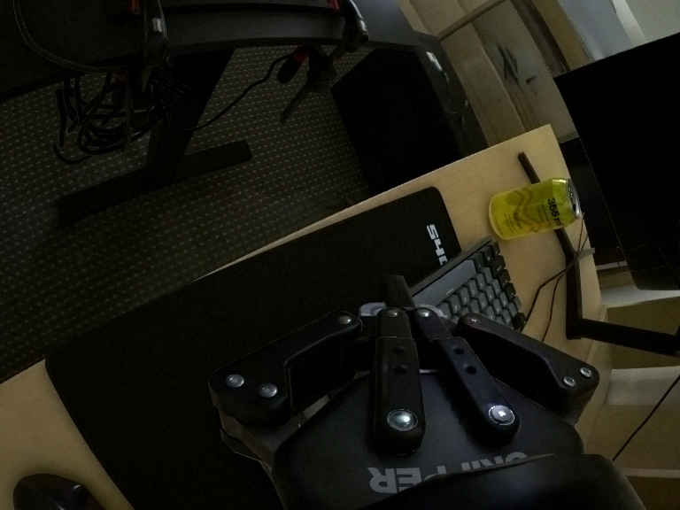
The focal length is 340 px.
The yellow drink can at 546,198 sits 36.2 cm from the camera.
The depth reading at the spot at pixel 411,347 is 9.7 cm.
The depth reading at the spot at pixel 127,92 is 27.1 cm.
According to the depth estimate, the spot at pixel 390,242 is 31.8 cm from the camera.
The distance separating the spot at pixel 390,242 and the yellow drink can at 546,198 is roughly 22.0 cm.
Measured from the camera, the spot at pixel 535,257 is 52.6 cm away.
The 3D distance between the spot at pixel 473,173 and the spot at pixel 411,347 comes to 40.6 cm.
